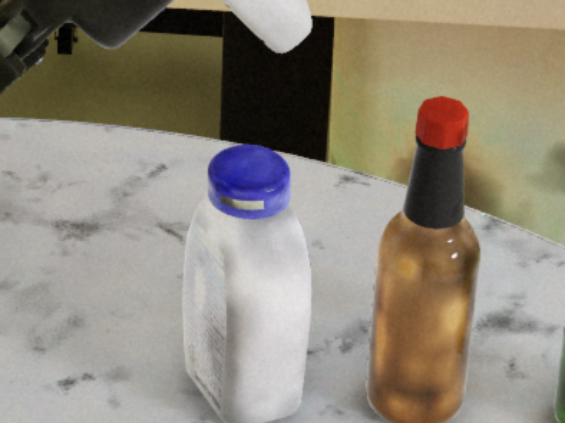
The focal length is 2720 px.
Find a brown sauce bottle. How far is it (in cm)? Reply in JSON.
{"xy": [430, 231], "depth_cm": 129.7}
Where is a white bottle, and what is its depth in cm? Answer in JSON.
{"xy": [244, 344], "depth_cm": 132.0}
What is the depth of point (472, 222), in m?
1.501
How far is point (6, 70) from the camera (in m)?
1.116
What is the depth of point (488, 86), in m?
1.666
